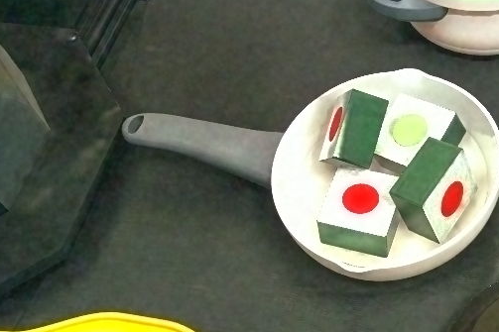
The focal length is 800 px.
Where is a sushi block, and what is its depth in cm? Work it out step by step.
Pixel: (373, 228)
Edge pixels: (351, 250), (369, 171)
Size in pixels = √((369 − 351)² + (250 − 171)²) = 81 px
Real size ≈ 4.1 cm
Distance = focal length × real size / size in pixels = 800 × 4.1 / 81 = 40.5 cm
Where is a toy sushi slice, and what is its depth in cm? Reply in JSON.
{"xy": [432, 193], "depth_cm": 36.9}
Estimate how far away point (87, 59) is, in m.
0.477
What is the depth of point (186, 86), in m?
0.487
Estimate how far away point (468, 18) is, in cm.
42.8
